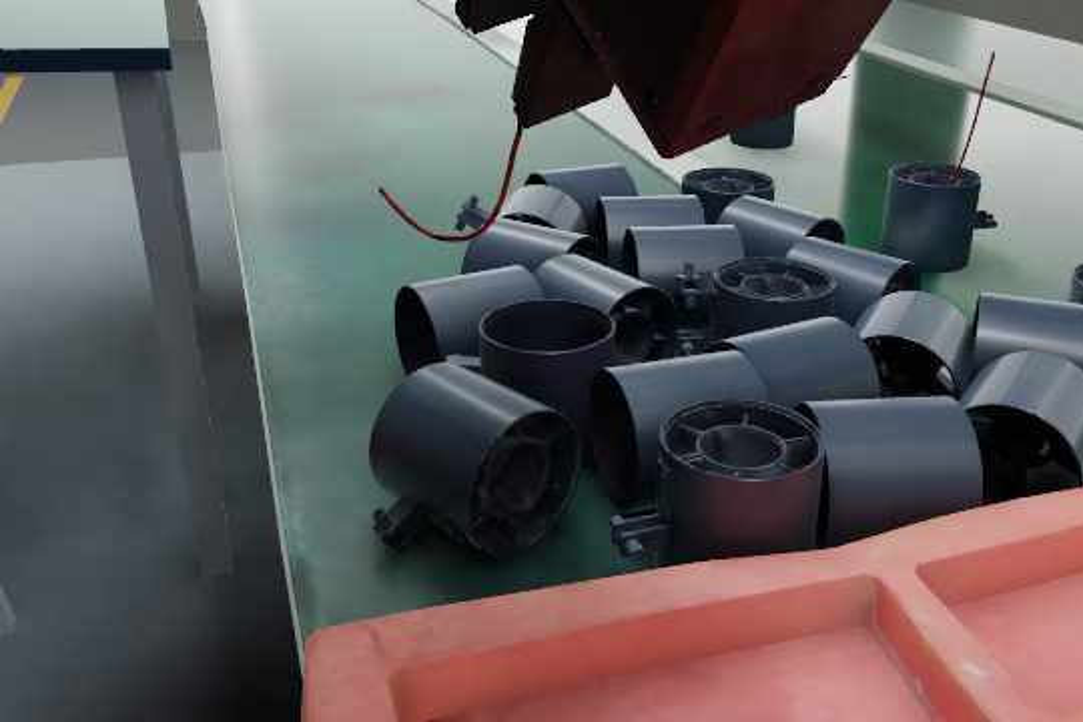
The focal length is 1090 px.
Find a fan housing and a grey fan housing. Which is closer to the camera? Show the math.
Fan housing: pixel (939, 239), depth ≈ 63.4 cm
Grey fan housing: pixel (450, 448), depth ≈ 35.7 cm
Compare the depths: 35.7 < 63.4
Answer: grey fan housing
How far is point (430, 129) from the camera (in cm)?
92.9
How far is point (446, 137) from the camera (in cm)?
90.6
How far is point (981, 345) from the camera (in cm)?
43.4
